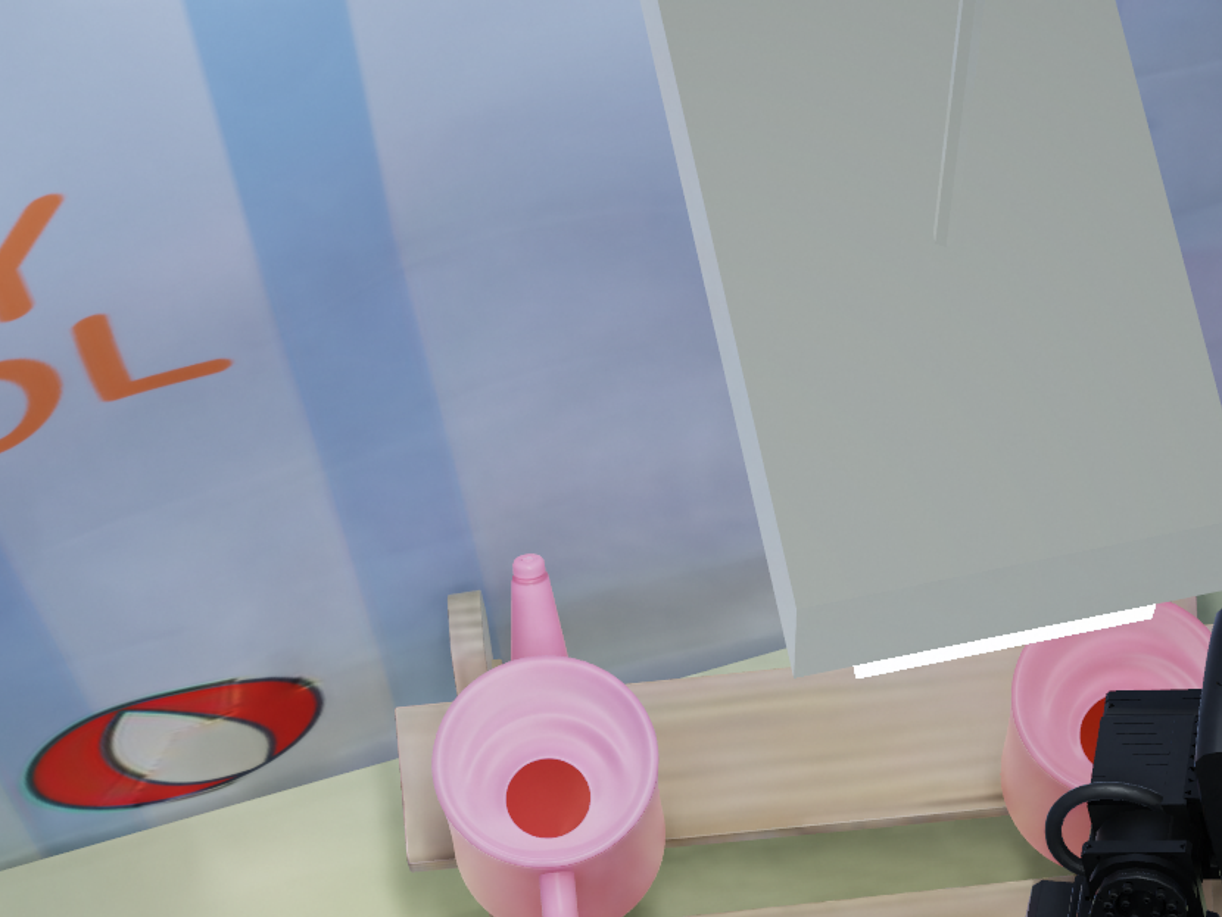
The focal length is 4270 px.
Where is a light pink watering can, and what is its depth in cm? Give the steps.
Location: (511, 751)
Edges: (452, 836), (643, 706)
Apparent size = √((643 − 452)² + (836 − 706)²) = 231 px
Real size ≈ 10.1 cm
Depth = focal length × real size ÷ apparent size = 4270 × 10.1 ÷ 231 = 186.7 cm
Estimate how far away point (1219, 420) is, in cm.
73.1
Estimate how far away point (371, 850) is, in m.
2.11
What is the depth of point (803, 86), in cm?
75.0
